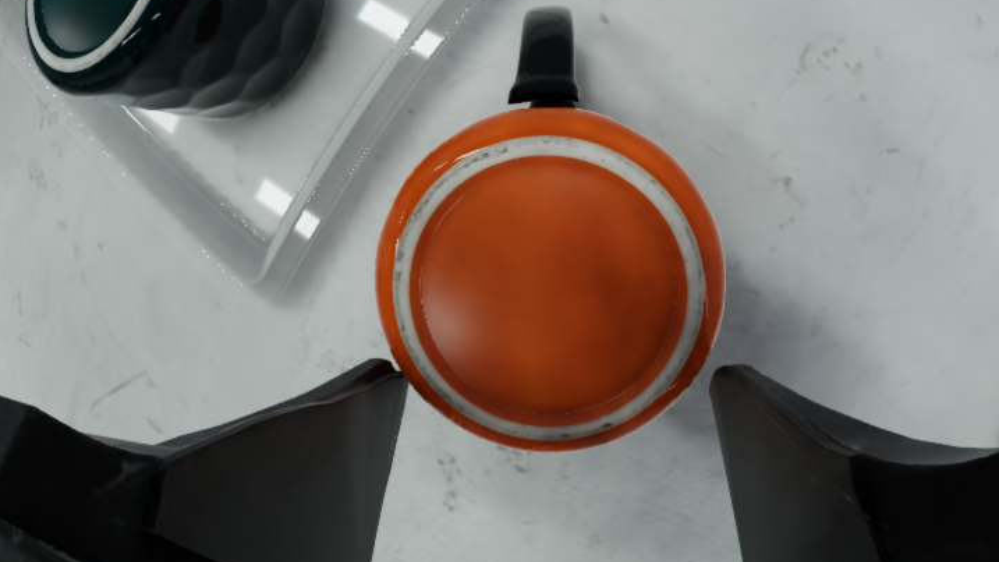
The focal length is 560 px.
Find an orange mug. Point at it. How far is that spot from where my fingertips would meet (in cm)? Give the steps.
Where the fingertips would meet: at (557, 359), depth ~ 14.3 cm
Orange mug: at (563, 269), depth ~ 12.4 cm
Forward = object depth - fingertip depth = 12.4 - 14.3 = -1.9 cm
Right of the fingertips ~ 0.2 cm
Down from the fingertips ~ -2.4 cm
Straight-line distance = sqrt(forward**2 + right**2 + down**2) = sqrt((-1.9)**2 + 0.2**2 + (-2.4)**2) = 3.1 cm
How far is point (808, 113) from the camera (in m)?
0.203
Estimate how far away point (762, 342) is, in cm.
21.5
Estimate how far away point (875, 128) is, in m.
0.203
